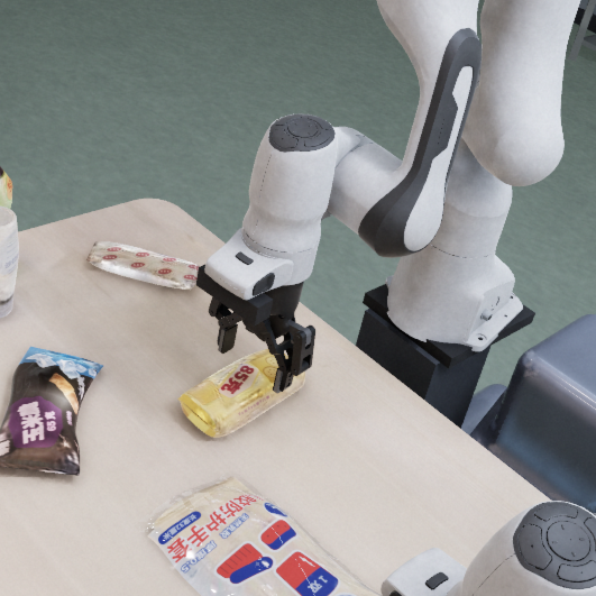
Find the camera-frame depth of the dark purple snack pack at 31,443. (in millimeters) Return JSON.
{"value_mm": 1148}

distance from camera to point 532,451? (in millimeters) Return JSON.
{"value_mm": 1476}

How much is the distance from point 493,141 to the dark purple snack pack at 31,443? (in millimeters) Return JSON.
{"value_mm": 627}

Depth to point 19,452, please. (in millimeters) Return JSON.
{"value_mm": 1140}

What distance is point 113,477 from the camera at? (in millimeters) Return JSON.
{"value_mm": 1162}

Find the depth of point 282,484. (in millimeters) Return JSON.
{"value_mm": 1198}

